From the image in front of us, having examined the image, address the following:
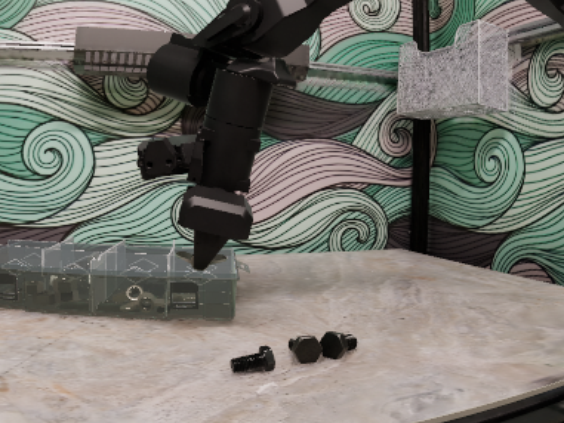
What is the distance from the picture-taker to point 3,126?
862 millimetres

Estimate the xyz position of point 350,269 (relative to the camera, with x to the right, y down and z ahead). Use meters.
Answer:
(0.110, 0.095, 0.840)

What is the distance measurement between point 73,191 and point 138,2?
38.1 cm

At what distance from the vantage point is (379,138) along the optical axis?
1107mm

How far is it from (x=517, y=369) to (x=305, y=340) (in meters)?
0.171

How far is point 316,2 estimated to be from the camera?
0.431 m

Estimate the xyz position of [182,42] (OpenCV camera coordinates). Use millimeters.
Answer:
(-102, -172, 509)

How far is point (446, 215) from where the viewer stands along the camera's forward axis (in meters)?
1.061

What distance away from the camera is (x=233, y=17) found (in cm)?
44.0

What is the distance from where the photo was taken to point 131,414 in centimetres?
29.9

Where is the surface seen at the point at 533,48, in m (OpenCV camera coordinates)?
(0.439, -0.277, 0.807)

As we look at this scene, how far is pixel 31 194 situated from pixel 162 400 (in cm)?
69.5

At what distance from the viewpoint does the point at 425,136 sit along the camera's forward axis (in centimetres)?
110.9

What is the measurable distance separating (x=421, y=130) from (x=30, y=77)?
2.635 feet

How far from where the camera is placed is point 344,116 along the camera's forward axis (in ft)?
3.533

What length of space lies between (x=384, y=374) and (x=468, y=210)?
68.8 centimetres

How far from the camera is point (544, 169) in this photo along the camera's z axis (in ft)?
2.636
